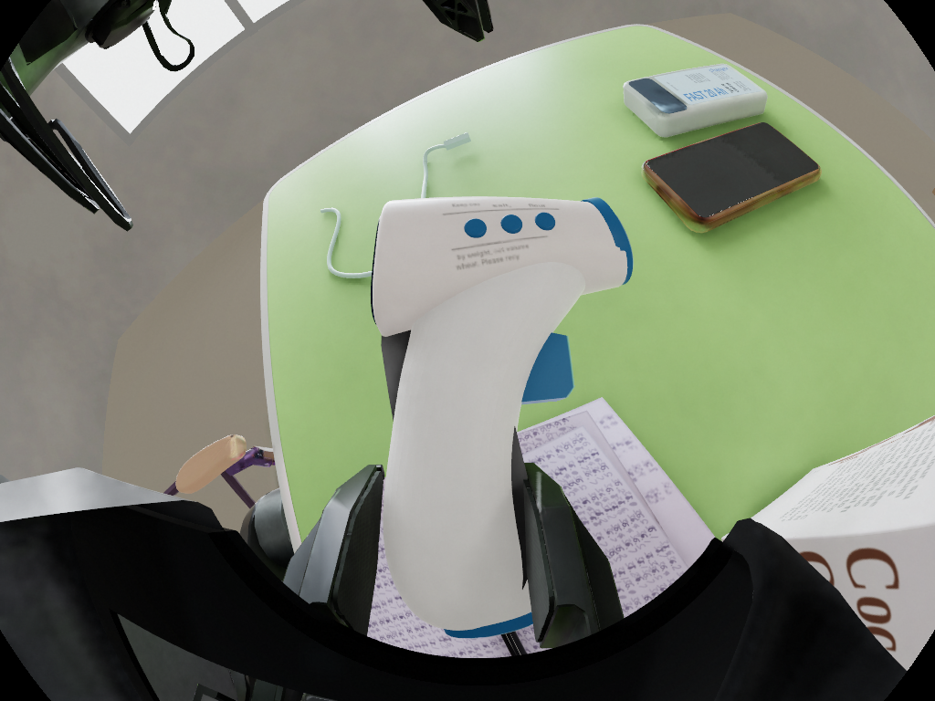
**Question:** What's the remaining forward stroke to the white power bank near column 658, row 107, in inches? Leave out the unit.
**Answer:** 8.9

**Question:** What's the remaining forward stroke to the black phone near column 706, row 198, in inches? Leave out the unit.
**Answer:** 6.1

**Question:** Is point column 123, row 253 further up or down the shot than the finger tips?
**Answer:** up

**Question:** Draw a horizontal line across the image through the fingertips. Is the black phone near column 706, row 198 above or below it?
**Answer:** above

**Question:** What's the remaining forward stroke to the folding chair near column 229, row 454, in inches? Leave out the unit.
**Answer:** 7.0

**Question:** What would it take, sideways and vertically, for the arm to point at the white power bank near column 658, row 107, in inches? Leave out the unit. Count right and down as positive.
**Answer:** 6.5, -6.1

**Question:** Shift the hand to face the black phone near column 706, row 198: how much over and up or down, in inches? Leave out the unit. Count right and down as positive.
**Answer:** 6.8, -3.2

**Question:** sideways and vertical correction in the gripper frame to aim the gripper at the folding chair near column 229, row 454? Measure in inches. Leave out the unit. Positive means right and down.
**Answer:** -10.4, 7.2

